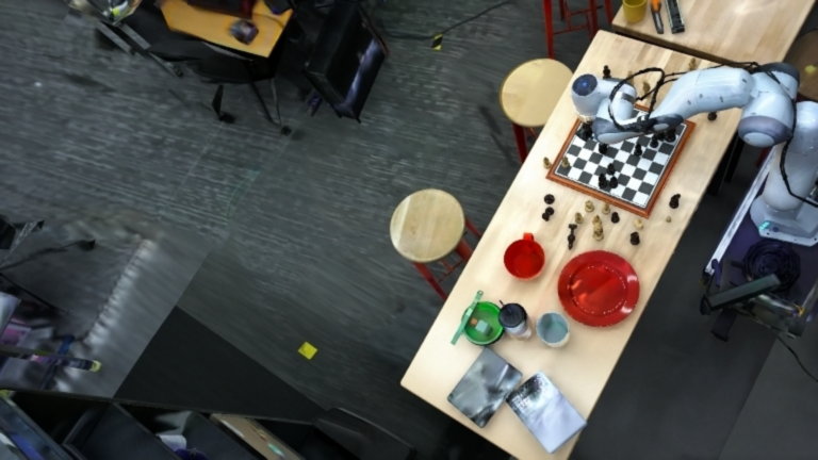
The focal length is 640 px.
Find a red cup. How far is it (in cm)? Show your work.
Location: (524, 267)
Endpoints: (512, 242), (538, 274)
Span in pixels = √((538 - 512)² + (274 - 242)²) = 41 px
Physical span ≈ 14.4 cm
Distance = focal length × physical span / span in pixels = 640 × 14.4 / 41 = 224.8 cm
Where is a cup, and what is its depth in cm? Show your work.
Location: (549, 332)
Endpoints: (553, 312), (553, 346)
Span in pixels = 346 - 312 = 34 px
Physical span ≈ 11.1 cm
Distance = focal length × physical span / span in pixels = 640 × 11.1 / 34 = 208.9 cm
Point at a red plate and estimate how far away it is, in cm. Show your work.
Location: (587, 288)
Endpoints: (557, 288), (640, 288)
Span in pixels = 640 - 557 = 83 px
Physical span ≈ 25.9 cm
Distance = focal length × physical span / span in pixels = 640 × 25.9 / 83 = 199.7 cm
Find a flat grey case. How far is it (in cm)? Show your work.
Location: (493, 384)
Endpoints: (464, 414), (505, 360)
Span in pixels = √((505 - 464)² + (414 - 360)²) = 68 px
Physical span ≈ 22.0 cm
Distance = focal length × physical span / span in pixels = 640 × 22.0 / 68 = 207.1 cm
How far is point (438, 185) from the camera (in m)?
3.52
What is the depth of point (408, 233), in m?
2.73
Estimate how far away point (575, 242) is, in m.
2.17
